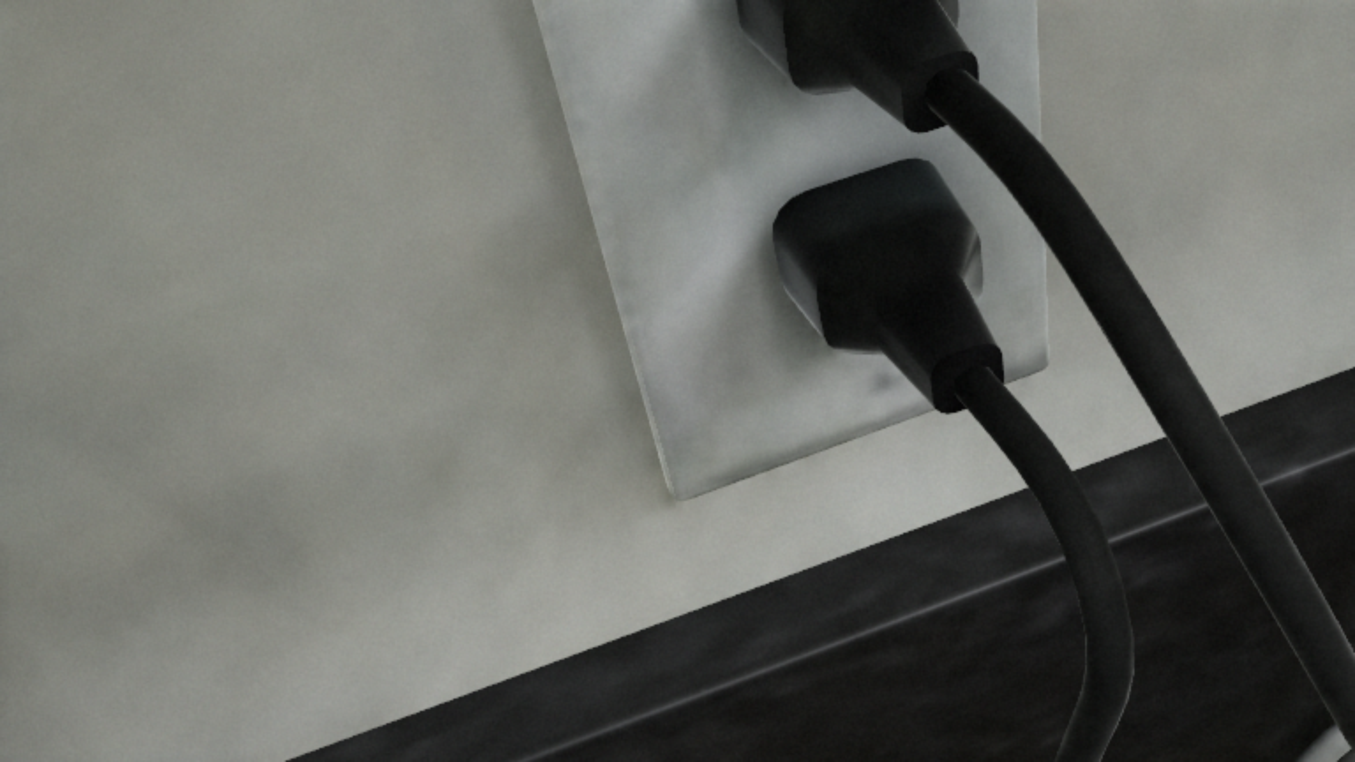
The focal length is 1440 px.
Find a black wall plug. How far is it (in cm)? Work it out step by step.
Location: (898, 258)
Endpoints: (812, 324), (982, 267)
Span in the image = √((982 − 812)² + (324 − 267)²) = 179 px
Real span ≈ 2.6 cm
Distance = focal length × real span / span in the image = 1440 × 2.6 / 179 = 20.9 cm
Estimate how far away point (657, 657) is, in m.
0.260
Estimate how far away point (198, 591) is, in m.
0.230
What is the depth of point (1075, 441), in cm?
26.9
